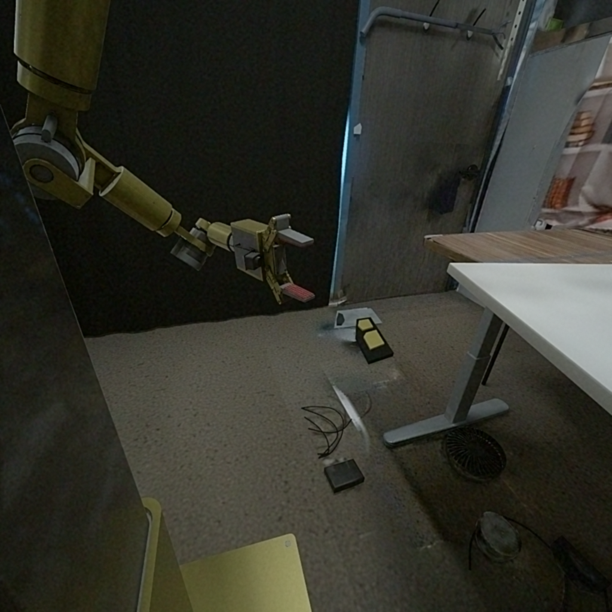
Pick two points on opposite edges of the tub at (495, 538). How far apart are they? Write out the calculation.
True size ≈ 12.5 cm
Edges: (482, 551), (510, 523)
Size in the image = √((510 - 482)² + (551 - 523)²) = 40 px
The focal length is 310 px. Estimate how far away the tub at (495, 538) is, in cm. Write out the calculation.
Distance from the camera = focal length · true size / size in the image = 310 · 12.5 / 40 = 96.9 cm
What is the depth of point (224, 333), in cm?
193.3
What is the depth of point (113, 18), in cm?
127.4
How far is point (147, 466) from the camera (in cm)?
114.6
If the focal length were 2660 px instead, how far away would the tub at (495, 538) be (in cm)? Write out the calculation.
Distance from the camera = focal length · true size / size in the image = 2660 · 12.5 / 40 = 831.2 cm
